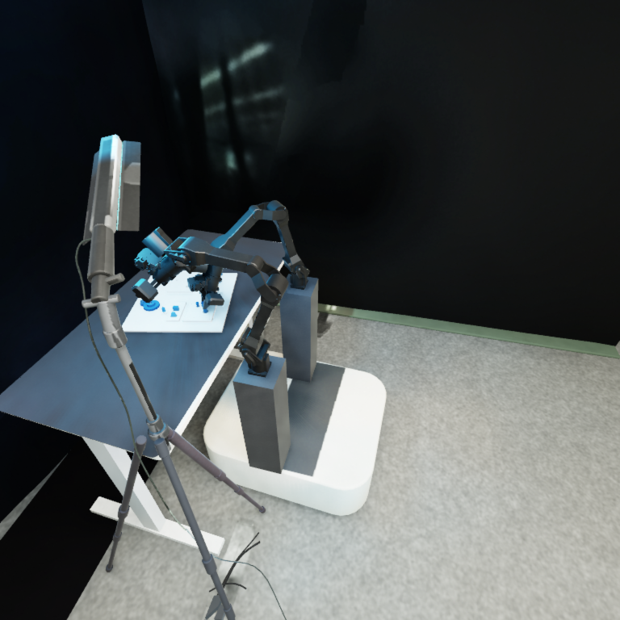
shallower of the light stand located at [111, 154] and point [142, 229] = light stand located at [111, 154]
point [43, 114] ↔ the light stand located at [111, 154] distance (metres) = 0.86
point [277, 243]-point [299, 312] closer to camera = point [299, 312]
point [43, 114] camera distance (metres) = 1.53
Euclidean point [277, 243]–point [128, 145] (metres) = 0.94
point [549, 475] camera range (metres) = 1.89
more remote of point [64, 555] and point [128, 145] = point [64, 555]
